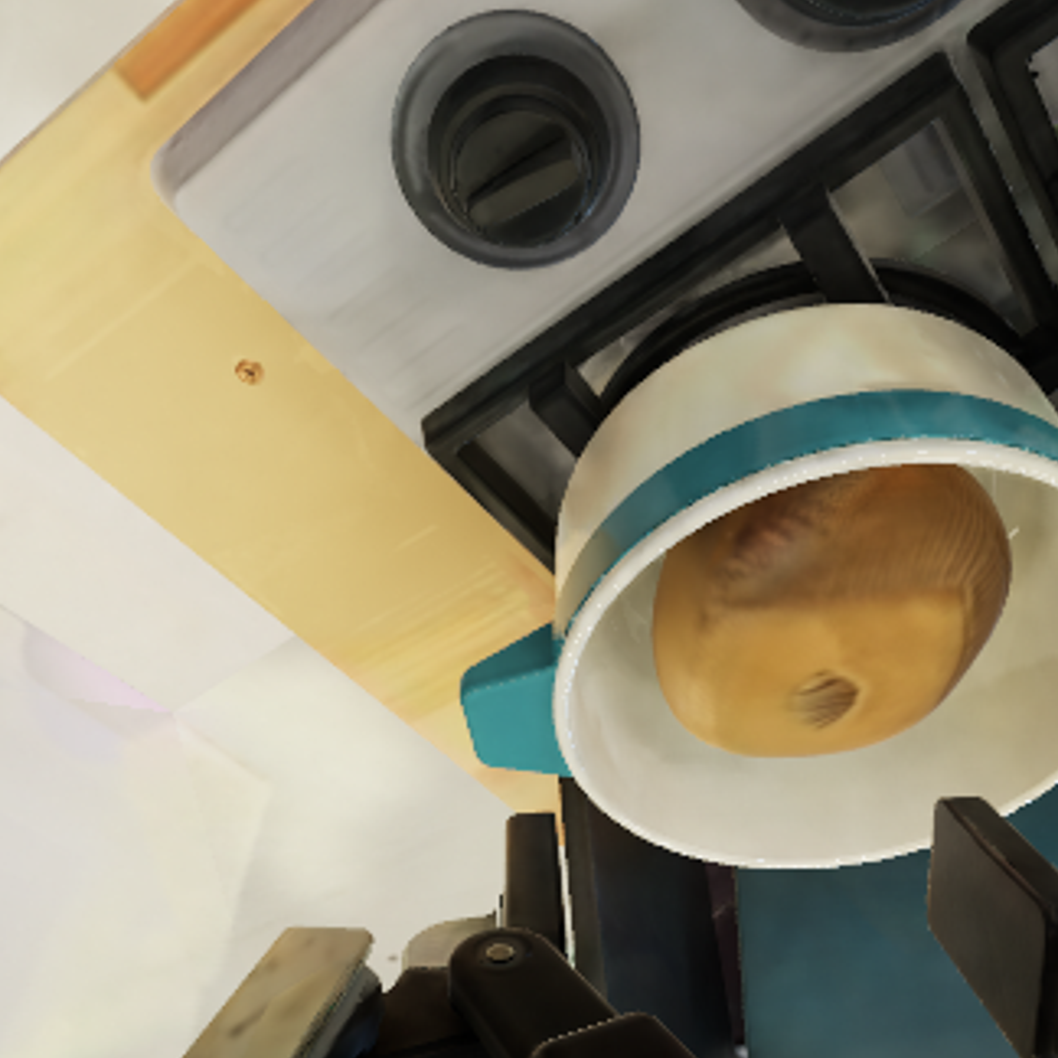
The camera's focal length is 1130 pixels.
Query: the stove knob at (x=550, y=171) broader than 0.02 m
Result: yes
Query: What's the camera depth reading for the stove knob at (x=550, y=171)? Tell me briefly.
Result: I'd say 0.210 m.
